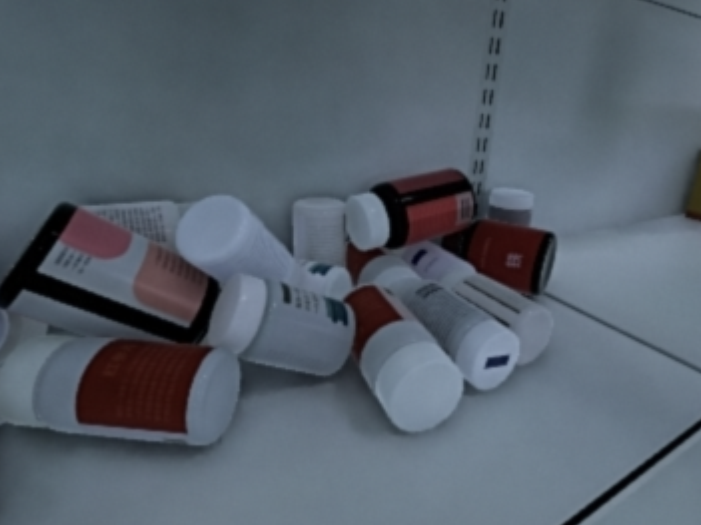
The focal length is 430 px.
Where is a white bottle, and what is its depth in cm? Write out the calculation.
Location: (318, 346)
Edge pixels: (213, 308), (353, 343)
Size in pixels = sqrt((353 - 213)**2 + (343 - 308)**2) = 144 px
True size ~ 8.5 cm
Depth = focal length * true size / size in pixels = 430 * 8.5 / 144 = 25.4 cm
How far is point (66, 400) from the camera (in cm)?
20.3
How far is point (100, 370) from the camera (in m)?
0.21
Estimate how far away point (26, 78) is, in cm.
26.0
